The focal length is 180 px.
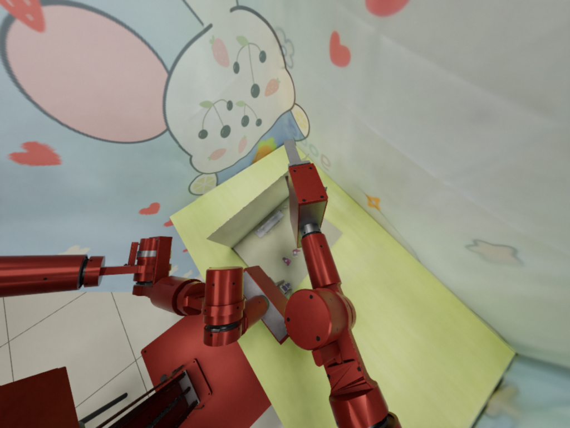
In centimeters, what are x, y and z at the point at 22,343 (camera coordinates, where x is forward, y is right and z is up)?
(112.9, -165.9, -81.8)

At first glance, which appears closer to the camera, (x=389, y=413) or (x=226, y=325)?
(x=389, y=413)

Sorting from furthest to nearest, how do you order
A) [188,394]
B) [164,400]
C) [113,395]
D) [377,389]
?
[113,395] → [188,394] → [164,400] → [377,389]

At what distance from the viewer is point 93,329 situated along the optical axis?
3.797 ft

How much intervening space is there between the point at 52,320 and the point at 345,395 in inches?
77.25

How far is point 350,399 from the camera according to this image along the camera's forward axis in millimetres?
159

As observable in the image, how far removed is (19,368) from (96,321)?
16.93 inches

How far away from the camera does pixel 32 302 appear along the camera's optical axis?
4.024ft

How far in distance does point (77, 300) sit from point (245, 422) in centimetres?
137.3

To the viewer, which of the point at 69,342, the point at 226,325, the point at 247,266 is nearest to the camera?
the point at 226,325

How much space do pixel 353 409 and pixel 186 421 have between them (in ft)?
3.555

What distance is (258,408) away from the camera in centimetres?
79.6

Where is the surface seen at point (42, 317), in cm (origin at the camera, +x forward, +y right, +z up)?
(118.7, -161.1, -69.0)

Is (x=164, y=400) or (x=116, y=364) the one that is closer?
(x=164, y=400)

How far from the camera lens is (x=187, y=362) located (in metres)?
0.865

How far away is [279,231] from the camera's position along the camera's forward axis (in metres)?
0.646

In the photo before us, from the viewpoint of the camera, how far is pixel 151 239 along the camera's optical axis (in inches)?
15.78

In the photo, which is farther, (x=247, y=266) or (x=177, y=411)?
(x=177, y=411)

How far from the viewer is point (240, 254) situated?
0.612 metres

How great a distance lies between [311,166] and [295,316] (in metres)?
0.208

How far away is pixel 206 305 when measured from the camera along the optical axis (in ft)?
0.780

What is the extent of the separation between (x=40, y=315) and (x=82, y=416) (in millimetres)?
703

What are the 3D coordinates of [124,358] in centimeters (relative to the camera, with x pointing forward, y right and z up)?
(109.3, -98.0, -88.4)
